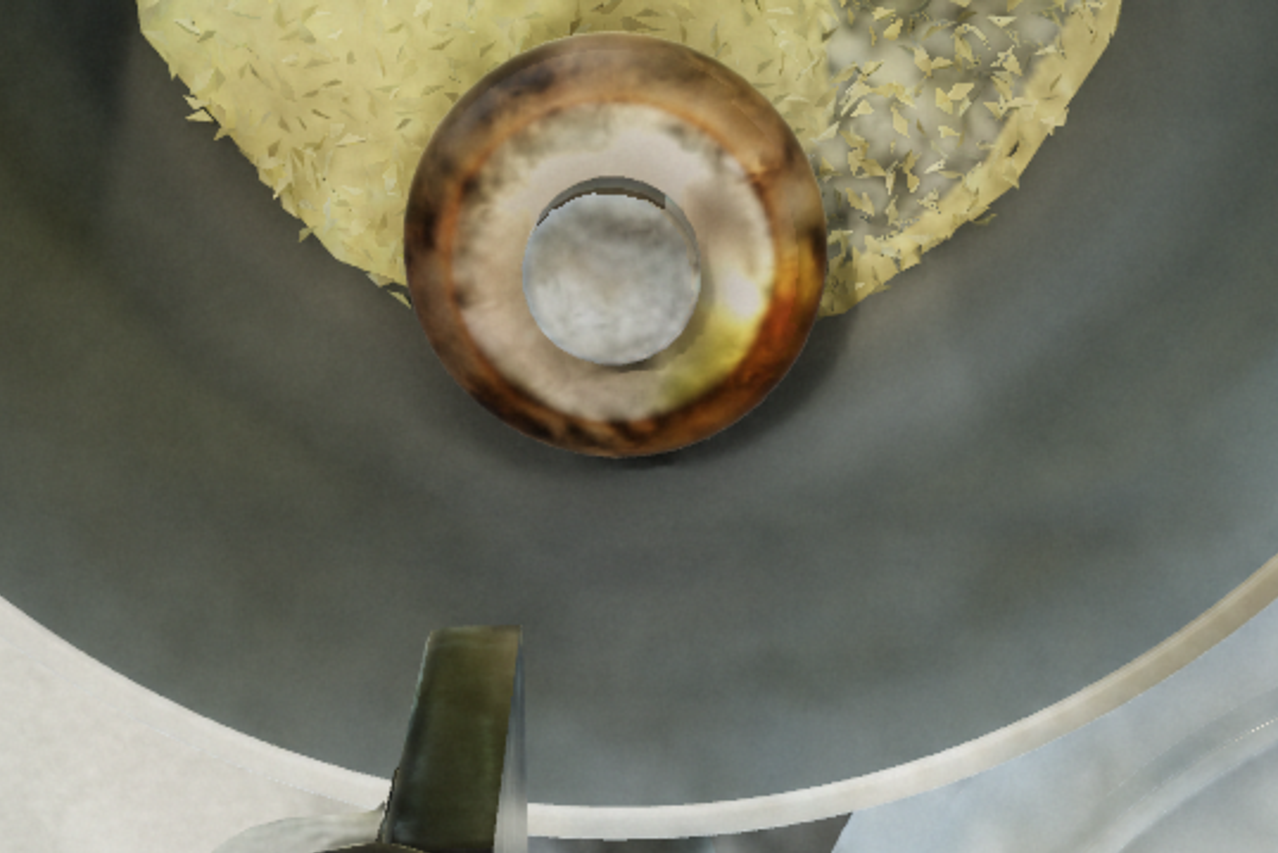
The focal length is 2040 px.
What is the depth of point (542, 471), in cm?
30.6
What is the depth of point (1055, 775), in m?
0.324
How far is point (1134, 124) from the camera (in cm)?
29.2
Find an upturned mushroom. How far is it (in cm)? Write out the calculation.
Pixel: (623, 172)
Endpoints: (616, 31), (616, 458)
Size in pixels = 458 − 31 = 427 px
Real size ≈ 5.8 cm
Depth = focal length × real size / size in pixels = 2040 × 5.8 / 427 = 27.7 cm
